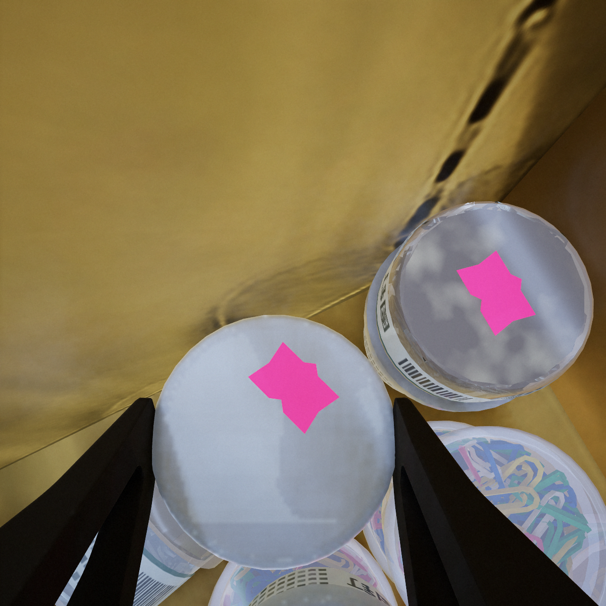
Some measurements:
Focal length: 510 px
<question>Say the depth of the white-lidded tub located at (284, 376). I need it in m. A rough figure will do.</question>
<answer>Approx. 0.12 meters.</answer>
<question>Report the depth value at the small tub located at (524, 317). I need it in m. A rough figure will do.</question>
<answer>Approx. 0.13 meters.</answer>
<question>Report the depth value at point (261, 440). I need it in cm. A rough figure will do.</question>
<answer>Approx. 12 centimeters.</answer>
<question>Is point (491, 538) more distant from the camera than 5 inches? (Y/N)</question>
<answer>N.</answer>
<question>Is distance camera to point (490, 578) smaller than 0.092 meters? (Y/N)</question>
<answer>Y.</answer>
